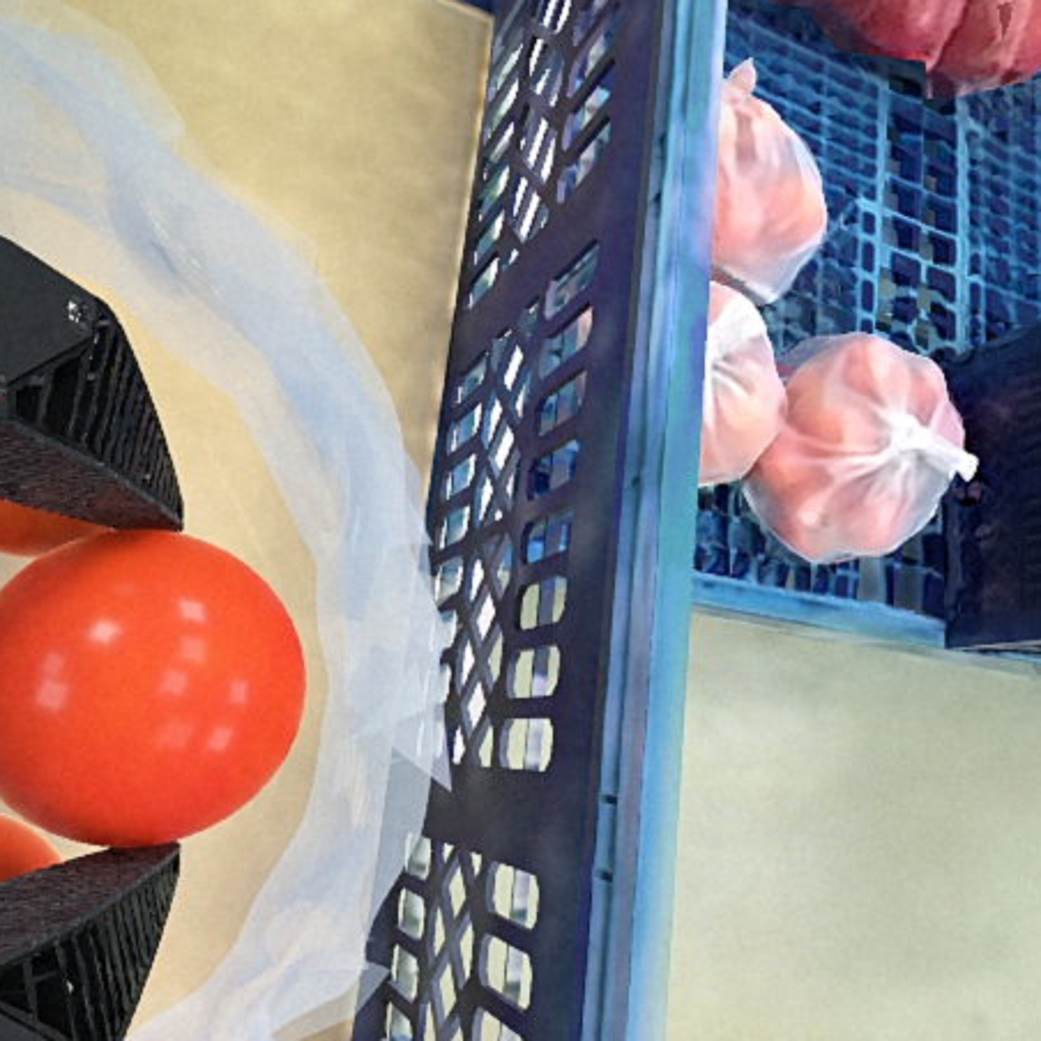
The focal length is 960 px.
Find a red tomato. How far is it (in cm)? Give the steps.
Pixel: (162, 641)
Edges: (131, 529), (131, 846)
Span in pixels = 846 - 529 = 317 px
Actual span ≈ 5.6 cm
Depth = focal length * actual span / span in pixels = 960 * 5.6 / 317 = 17.0 cm
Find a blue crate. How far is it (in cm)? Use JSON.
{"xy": [599, 869], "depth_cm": 20.8}
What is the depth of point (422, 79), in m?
0.36
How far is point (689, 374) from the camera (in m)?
0.21
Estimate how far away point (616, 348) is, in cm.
22.3
